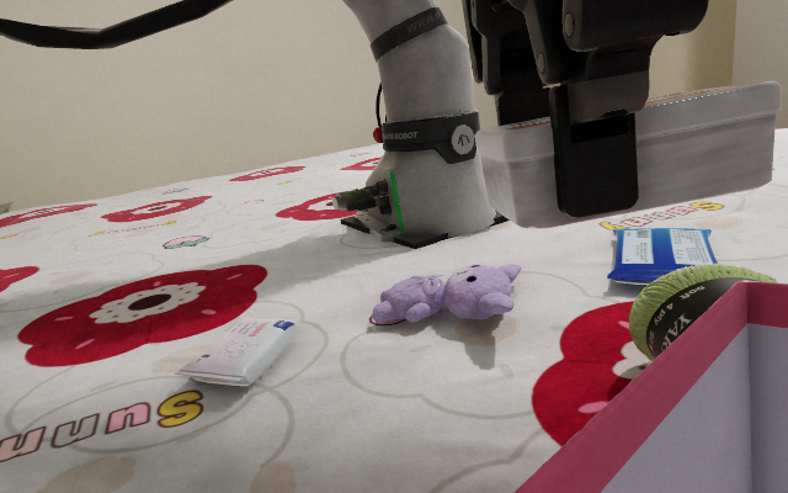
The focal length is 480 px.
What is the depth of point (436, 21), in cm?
52.0
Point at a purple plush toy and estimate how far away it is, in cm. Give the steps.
Location: (425, 298)
Edge pixels: (380, 297), (510, 290)
Span in the image = sqrt((510 - 380)^2 + (297 - 290)^2) = 130 px
True span: about 11.1 cm
Distance from the camera = focal length * true span / span in the image = 480 * 11.1 / 130 = 41.0 cm
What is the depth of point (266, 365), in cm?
34.2
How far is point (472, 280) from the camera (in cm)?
37.2
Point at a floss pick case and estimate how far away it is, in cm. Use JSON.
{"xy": [739, 141], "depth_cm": 14.4}
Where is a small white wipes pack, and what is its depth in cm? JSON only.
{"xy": [260, 339], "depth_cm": 35.1}
